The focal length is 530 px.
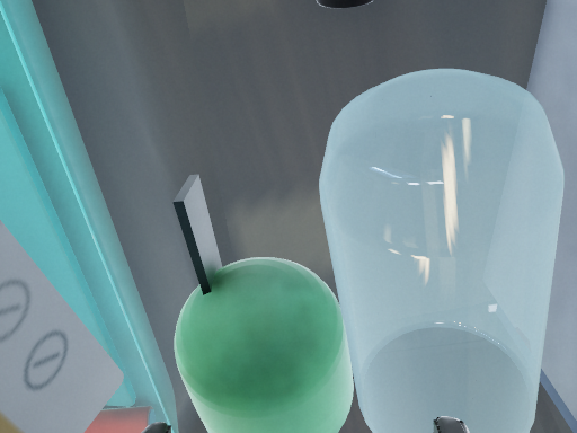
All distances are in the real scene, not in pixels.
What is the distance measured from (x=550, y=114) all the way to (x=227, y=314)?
79 millimetres

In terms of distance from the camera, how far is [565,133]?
10.6 centimetres

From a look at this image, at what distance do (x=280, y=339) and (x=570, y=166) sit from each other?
0.068 meters

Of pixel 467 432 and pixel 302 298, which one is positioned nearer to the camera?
pixel 467 432

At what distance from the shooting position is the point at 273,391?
106 millimetres

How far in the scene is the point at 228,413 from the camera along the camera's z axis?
110 mm

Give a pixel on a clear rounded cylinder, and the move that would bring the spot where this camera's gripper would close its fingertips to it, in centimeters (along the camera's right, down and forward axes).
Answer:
(438, 156), offset (2.0, -5.2, -2.2)

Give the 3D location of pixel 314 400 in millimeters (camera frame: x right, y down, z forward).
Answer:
(6, 39, 113)

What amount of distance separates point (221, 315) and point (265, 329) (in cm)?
1.0

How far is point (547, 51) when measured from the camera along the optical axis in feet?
0.349

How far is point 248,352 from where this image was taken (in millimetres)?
107

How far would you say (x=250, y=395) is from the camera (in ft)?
0.349

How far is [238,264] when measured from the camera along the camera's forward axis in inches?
4.90

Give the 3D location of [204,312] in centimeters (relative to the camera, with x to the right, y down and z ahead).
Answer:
(-1.8, 2.1, 11.4)

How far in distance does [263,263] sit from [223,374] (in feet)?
0.090

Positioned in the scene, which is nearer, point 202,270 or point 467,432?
point 467,432

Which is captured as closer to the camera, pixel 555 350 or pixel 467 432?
pixel 467 432

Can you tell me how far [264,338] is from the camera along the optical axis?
10.8cm
